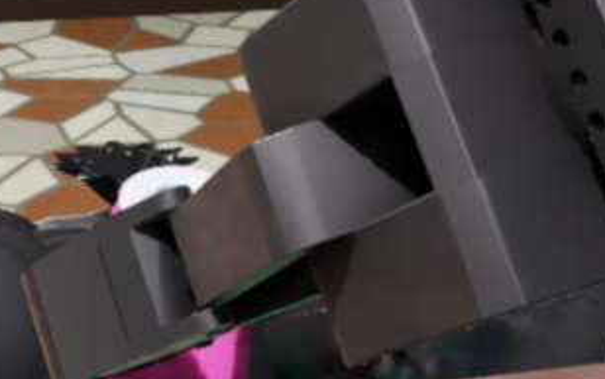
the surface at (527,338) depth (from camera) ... 1.673 m.
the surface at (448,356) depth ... 1.653 m.
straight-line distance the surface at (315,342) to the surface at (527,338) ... 0.258 m.
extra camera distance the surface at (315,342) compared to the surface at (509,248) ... 1.506 m.
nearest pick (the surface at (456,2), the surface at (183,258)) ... The surface at (456,2).
